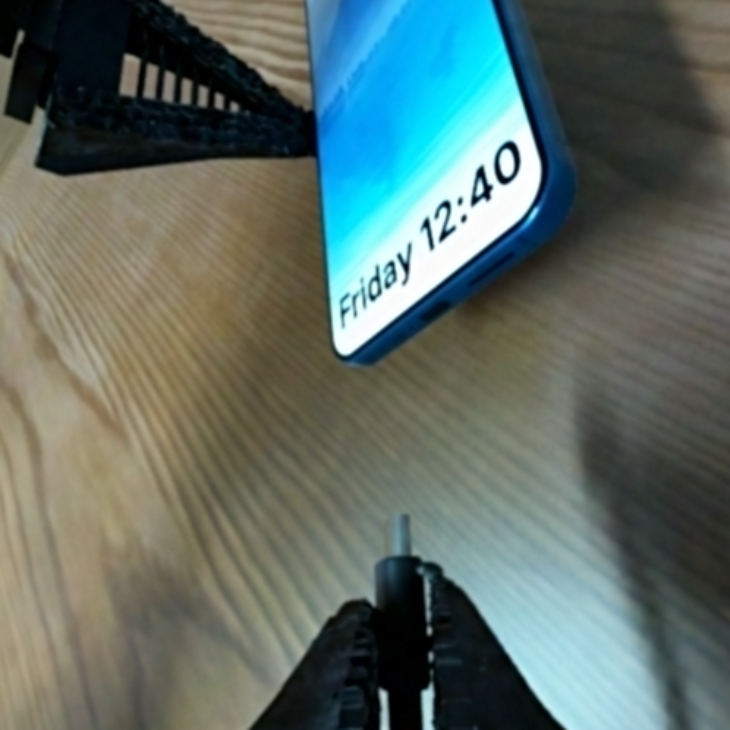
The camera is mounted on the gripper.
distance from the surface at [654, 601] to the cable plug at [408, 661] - 6.7 centimetres
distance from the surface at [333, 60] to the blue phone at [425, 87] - 6.1 centimetres
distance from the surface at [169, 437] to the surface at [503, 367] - 15.9 centimetres
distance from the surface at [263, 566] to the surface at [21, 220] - 42.4 centimetres
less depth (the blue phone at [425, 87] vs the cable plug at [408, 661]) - the cable plug
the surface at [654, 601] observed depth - 11.6 centimetres
